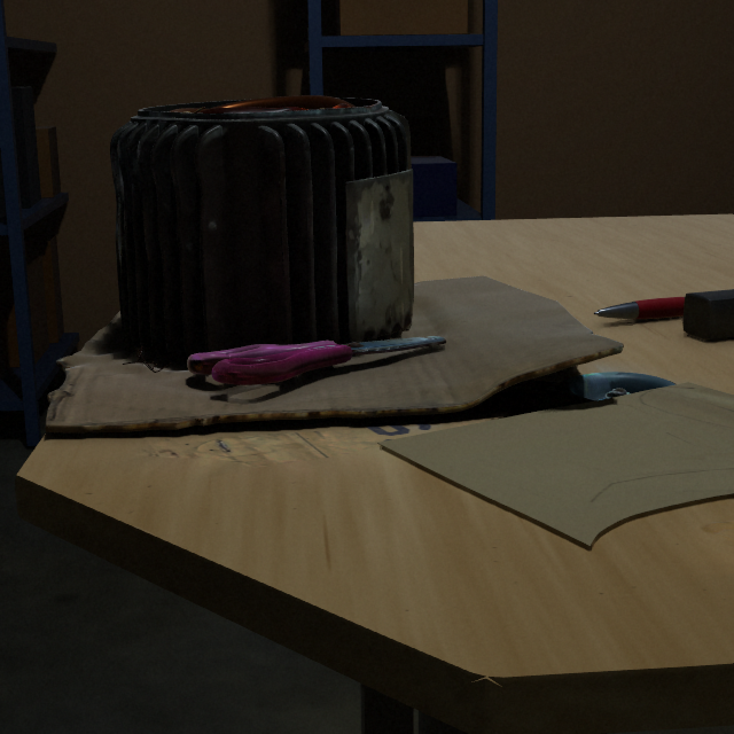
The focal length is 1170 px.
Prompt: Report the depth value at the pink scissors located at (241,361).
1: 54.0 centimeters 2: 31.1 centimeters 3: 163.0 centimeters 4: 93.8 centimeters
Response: 1

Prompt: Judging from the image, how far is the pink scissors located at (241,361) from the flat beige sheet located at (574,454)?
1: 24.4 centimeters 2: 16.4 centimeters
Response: 2

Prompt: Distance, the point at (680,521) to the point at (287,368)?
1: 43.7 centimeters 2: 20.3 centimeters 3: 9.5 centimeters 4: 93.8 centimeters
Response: 2

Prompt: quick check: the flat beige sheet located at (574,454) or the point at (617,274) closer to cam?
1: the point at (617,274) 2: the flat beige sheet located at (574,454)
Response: 2

